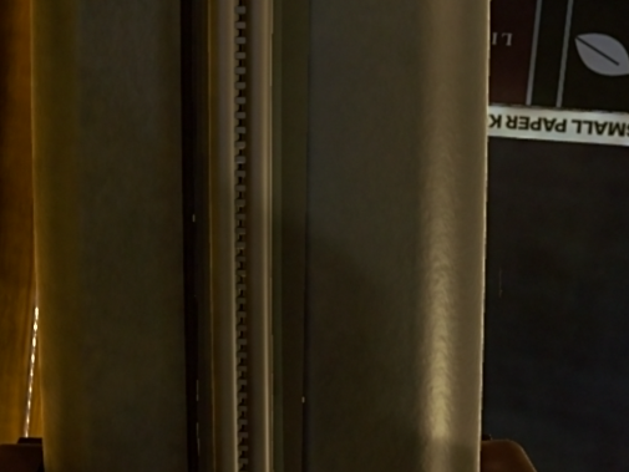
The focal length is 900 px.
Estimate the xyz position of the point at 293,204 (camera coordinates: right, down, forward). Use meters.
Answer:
(-0.002, -0.003, 0.074)

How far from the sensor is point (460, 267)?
0.078m

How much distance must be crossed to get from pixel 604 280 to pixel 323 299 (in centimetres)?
49.2

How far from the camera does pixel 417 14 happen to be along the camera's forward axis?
2.81 inches

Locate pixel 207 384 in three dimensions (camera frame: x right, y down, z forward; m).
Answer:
(-0.009, 0.013, 0.077)

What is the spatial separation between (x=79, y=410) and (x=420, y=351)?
0.100ft

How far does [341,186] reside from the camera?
0.074 m

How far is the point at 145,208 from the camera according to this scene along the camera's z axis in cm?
7.5

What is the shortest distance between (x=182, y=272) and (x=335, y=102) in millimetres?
19

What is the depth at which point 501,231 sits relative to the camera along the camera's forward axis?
54.5 centimetres

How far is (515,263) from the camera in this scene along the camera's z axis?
21.54 inches

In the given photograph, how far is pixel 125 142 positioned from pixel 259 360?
0.021 metres

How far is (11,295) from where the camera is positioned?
21.3 centimetres

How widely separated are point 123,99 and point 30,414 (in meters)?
0.166

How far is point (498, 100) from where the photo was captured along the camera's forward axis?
320 mm

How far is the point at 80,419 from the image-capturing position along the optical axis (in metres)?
0.080

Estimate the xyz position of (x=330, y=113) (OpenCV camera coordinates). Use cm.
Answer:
(0.1, -1.0, 7.2)

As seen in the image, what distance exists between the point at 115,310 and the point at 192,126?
18mm
